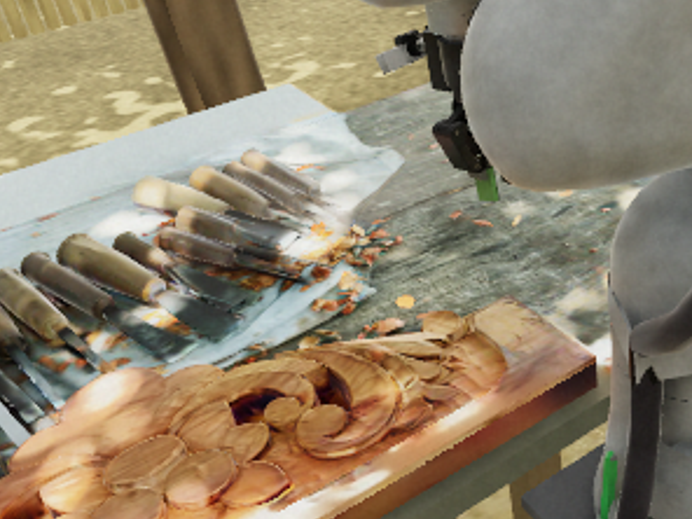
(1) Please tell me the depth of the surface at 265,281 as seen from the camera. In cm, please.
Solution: 94.2
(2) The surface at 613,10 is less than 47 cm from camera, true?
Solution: Yep
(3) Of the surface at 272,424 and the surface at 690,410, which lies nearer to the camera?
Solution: surface at 690,410
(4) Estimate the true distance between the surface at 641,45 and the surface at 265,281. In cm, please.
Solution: 65.0
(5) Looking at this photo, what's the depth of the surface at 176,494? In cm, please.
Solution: 65.6
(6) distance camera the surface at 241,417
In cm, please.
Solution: 75.6
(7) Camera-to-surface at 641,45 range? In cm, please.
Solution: 33.6
